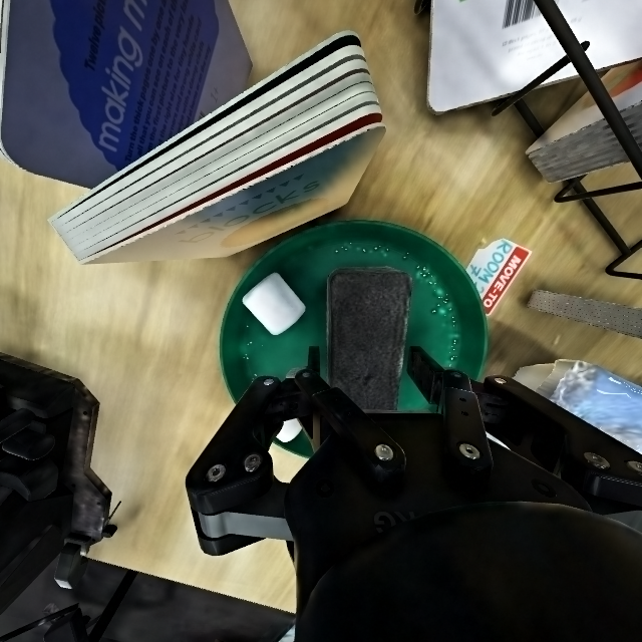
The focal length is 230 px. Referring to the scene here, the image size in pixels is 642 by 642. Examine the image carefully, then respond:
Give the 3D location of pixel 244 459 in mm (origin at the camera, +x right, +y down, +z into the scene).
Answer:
(-23, 42, 69)

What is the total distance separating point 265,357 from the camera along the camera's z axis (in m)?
0.176

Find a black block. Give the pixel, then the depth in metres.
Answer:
[352,368], 0.146 metres

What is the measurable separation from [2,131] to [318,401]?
115 mm

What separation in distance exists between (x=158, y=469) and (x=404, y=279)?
278 mm

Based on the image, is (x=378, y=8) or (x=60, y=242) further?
(x=60, y=242)

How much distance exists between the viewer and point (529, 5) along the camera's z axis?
0.098m

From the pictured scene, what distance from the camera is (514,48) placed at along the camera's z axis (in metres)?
0.105

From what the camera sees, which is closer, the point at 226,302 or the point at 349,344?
the point at 349,344

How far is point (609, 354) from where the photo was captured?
0.593 ft

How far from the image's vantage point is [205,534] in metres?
0.065

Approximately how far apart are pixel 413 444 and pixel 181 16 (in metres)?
0.170

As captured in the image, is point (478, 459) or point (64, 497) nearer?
point (478, 459)

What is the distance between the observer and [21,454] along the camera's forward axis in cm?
16.0

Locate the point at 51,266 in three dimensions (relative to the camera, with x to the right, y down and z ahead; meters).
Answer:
(-0.191, -0.039, 0.160)

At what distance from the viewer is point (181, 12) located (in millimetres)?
79

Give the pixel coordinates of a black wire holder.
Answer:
[612,111]

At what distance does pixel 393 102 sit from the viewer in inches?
5.20

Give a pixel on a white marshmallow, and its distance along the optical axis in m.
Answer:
(268,306), 0.135 m

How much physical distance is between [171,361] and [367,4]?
25.6cm
